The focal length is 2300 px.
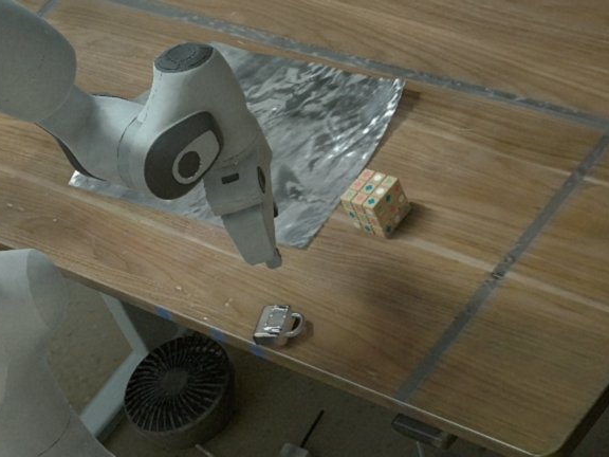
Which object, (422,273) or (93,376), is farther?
(93,376)

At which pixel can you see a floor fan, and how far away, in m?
[191,409], 3.971 m

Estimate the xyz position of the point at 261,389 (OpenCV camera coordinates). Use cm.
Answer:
(-7.6, 28.4, 406.3)

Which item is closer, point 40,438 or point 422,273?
point 40,438

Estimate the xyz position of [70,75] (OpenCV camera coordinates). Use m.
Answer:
(-0.247, -0.161, 2.435)

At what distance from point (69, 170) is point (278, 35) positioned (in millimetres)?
356

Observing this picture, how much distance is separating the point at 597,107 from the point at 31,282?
847 mm

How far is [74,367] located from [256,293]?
1408 mm

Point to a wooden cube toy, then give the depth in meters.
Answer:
(386,201), 2.891 meters

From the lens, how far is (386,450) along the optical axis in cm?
386.2

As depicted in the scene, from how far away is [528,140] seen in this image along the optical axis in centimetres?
295.2

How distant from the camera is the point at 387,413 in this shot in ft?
12.863

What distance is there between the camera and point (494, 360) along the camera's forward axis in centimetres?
270.2

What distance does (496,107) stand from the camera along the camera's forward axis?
3.018 meters

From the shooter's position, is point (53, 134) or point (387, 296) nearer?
point (53, 134)

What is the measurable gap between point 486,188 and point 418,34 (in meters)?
0.354

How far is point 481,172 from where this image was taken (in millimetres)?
2938

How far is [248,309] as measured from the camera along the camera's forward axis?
2908mm

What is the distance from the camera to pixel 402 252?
9.465ft
